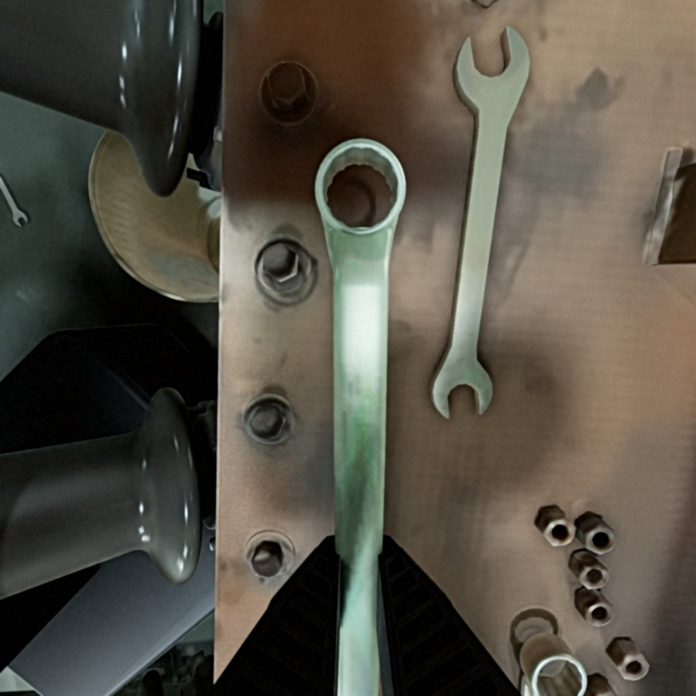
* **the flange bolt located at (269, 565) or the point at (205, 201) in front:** The flange bolt located at (269, 565)
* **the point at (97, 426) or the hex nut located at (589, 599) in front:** The hex nut located at (589, 599)
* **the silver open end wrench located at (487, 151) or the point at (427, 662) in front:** The point at (427, 662)
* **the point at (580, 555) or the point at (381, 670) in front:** The point at (381, 670)
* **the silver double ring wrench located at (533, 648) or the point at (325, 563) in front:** The point at (325, 563)
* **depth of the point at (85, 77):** 0.141 metres
